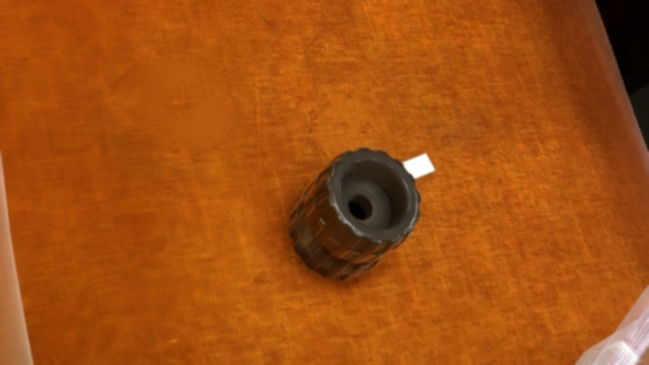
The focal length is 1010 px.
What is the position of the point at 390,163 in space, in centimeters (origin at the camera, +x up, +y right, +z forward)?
(1.0, 3.7, 56.5)

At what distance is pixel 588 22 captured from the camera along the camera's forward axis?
2.638 feet

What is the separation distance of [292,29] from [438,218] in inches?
6.07

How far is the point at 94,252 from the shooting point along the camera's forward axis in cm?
55.0

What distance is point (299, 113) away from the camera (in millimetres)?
633

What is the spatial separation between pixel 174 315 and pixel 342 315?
0.326ft

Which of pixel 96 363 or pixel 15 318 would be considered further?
pixel 96 363

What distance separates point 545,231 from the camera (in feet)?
2.206

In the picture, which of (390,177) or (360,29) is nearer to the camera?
(390,177)

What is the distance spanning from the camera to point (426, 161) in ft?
2.139

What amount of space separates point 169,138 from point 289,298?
0.383ft

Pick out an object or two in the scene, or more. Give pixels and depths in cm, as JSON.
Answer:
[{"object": "toy wheel", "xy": [398, 213], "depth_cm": 56.8}]

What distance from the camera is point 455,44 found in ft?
2.318

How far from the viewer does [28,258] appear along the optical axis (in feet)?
1.767

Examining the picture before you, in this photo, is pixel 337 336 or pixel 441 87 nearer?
pixel 337 336

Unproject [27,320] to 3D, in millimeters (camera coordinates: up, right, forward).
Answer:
(-72, -154, 526)

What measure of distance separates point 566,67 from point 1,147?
412 millimetres

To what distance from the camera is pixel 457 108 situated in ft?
2.246
